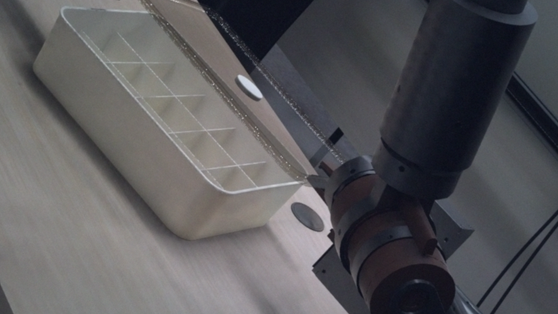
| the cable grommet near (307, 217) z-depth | 1.56 meters |
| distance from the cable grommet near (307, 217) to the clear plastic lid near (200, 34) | 0.29 meters |
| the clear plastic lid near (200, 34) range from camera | 1.40 meters |
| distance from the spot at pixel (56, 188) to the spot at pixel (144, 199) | 0.11 meters |
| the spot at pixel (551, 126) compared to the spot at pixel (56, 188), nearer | The spot at pixel (56, 188) |
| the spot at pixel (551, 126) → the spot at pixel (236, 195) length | 0.86 meters |
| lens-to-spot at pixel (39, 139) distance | 1.32 meters |
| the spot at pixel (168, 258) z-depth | 1.29 meters |
